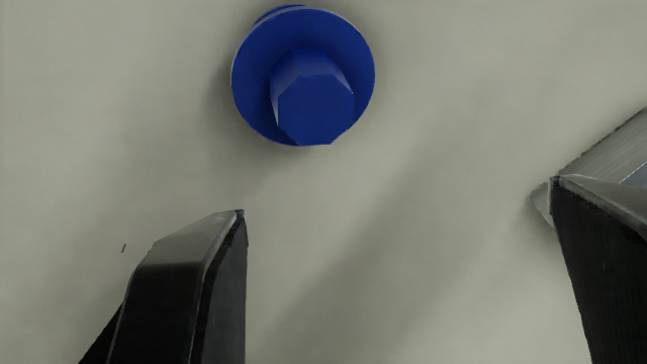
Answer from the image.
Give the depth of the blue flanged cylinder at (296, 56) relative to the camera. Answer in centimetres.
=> From the lens, the blue flanged cylinder at (296, 56) is about 11.7 cm away.
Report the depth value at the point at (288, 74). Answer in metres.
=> The camera sees the point at (288, 74) at a depth of 0.113 m.
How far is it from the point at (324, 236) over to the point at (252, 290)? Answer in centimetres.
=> The point at (324, 236) and the point at (252, 290) sit about 1.9 cm from each other.
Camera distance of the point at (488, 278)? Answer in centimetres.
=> From the lens, the point at (488, 278) is about 16.8 cm away.
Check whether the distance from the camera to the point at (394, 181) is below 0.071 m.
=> No
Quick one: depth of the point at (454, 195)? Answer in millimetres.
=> Along the camera's viewing axis, the point at (454, 195) is 156 mm out.
